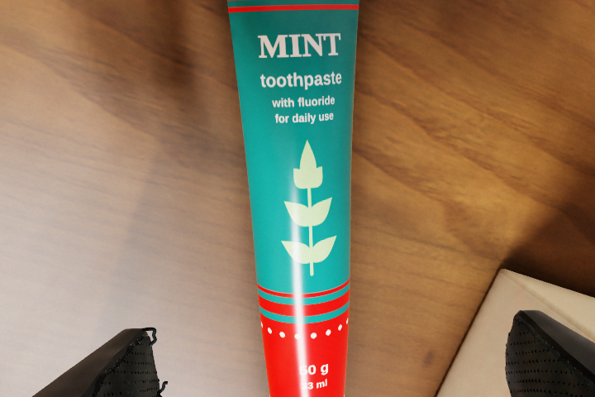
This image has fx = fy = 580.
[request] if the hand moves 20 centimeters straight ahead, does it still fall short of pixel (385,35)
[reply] no
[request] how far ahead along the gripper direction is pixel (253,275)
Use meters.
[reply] 0.057 meters
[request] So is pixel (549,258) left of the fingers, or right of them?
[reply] right
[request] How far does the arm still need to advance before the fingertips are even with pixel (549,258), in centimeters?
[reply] 7.5 centimeters
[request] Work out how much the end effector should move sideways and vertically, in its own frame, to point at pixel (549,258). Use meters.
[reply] right 0.073 meters, down 0.033 meters
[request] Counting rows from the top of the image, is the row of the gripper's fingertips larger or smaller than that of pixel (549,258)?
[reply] larger
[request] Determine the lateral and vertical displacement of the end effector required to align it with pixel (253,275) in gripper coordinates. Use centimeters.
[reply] left 1.8 centimeters, down 2.6 centimeters
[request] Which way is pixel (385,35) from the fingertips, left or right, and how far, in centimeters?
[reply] right 1.7 centimeters
